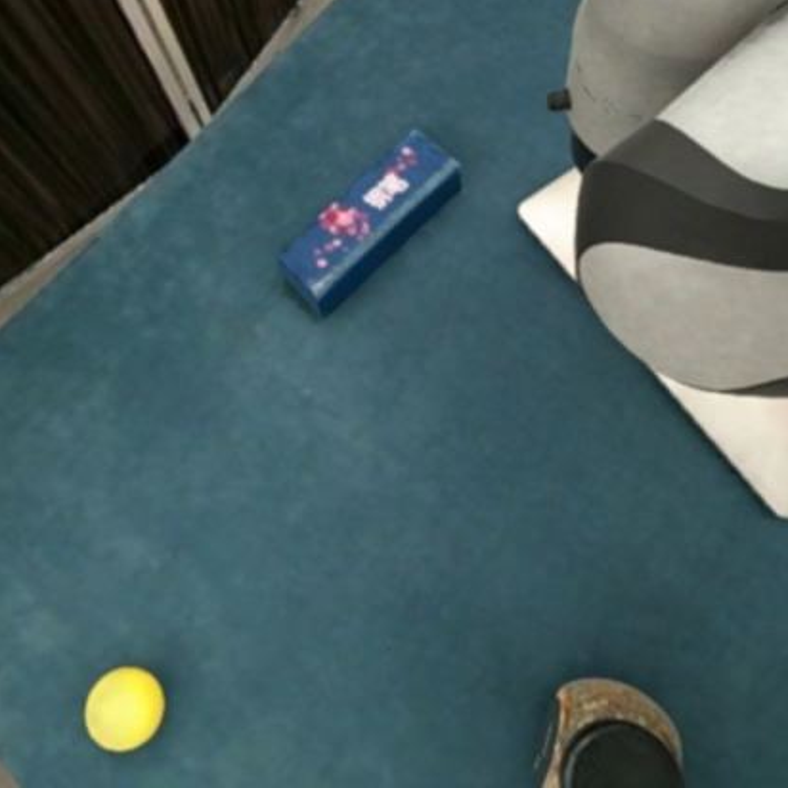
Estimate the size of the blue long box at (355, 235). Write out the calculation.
Real size ≈ 16.4 cm
Opposite edges: (298, 290), (444, 151)
Size in pixels = √((444 − 298)² + (290 − 151)²) = 202 px
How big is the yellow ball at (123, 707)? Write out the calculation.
Real size ≈ 4.8 cm
Opposite edges: (98, 682), (151, 735)
Size in pixels = √((151 − 98)² + (735 − 682)²) = 75 px
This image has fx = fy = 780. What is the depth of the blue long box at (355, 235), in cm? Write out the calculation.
Depth = focal length × real size / size in pixels = 780 × 16.4 / 202 = 63.3 cm
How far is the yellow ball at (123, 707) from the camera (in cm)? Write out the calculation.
Depth = focal length × real size / size in pixels = 780 × 4.8 / 75 = 49.9 cm
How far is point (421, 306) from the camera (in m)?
0.626
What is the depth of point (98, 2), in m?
1.087
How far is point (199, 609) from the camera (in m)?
0.564
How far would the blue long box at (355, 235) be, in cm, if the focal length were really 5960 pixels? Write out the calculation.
Depth = focal length × real size / size in pixels = 5960 × 16.4 / 202 = 483.9 cm
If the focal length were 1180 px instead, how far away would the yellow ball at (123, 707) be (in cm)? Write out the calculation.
Depth = focal length × real size / size in pixels = 1180 × 4.8 / 75 = 75.5 cm
